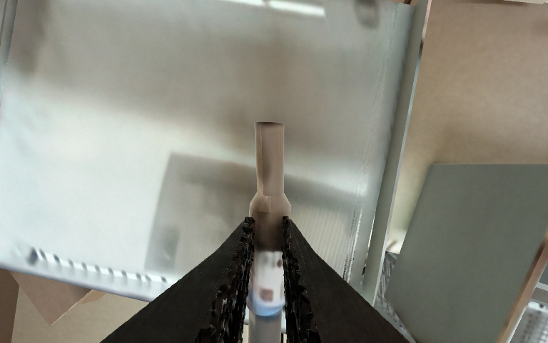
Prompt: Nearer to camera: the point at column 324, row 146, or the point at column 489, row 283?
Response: the point at column 324, row 146

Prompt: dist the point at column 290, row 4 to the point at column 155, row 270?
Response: 9.5 inches

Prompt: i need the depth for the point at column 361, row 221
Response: 5.6 inches

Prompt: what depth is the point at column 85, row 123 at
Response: 6.0 inches

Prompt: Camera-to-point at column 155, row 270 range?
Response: 6.1 inches

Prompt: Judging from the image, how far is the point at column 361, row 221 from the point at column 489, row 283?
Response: 7.2 inches

